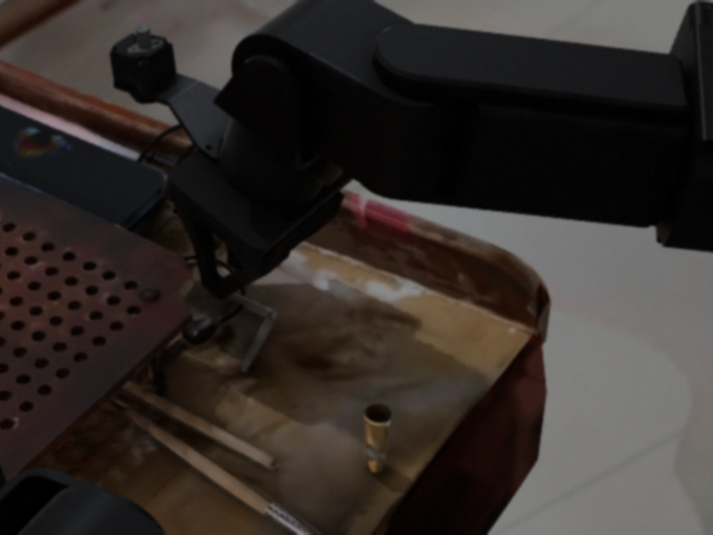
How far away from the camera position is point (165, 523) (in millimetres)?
977

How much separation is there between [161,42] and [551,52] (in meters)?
0.223

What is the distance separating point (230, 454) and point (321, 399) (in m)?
0.063

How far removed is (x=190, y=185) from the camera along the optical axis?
1006 millimetres

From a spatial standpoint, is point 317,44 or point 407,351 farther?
point 407,351

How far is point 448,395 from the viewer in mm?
1054

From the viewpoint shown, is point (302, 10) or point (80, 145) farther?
point (80, 145)

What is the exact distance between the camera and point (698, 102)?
36.33 inches

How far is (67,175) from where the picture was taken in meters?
1.122

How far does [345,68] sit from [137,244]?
183 mm

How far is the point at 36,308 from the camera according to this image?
1009 mm

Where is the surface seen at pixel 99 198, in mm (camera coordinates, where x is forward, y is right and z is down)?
(1108, -145, -39)

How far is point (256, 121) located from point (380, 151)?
2.70 inches

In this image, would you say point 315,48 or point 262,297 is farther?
point 262,297

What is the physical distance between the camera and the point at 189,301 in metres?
1.106

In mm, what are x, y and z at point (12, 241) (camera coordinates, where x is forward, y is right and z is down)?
(1046, -183, -14)

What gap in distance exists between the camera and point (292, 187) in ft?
3.288
